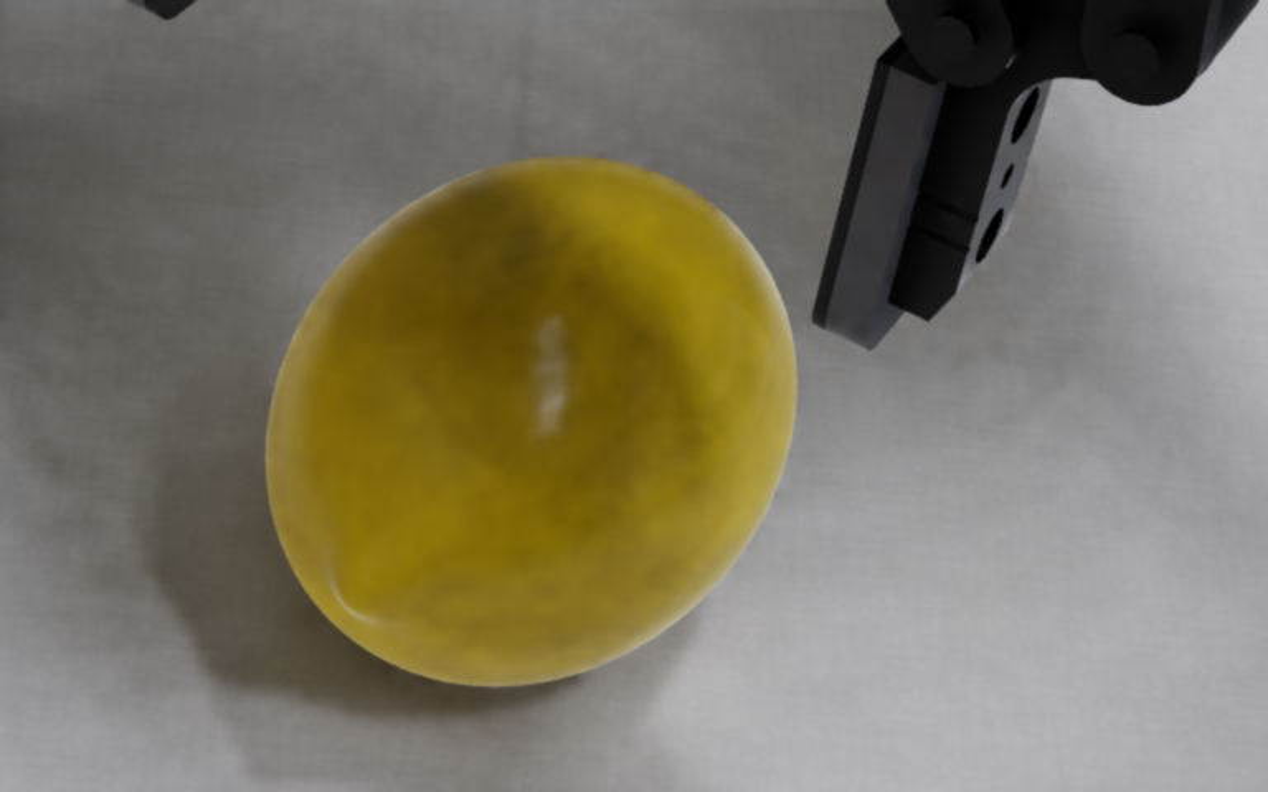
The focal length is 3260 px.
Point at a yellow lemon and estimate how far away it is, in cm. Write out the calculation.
Location: (601, 482)
Opposite edges: (330, 621), (731, 221)
Size in pixels = sqrt((731 - 330)^2 + (621 - 221)^2) = 566 px
Real size ≈ 7.1 cm
Depth = focal length * real size / size in pixels = 3260 * 7.1 / 566 = 40.9 cm
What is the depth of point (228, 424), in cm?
45.1
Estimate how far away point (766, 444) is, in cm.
40.1
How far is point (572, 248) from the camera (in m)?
0.390
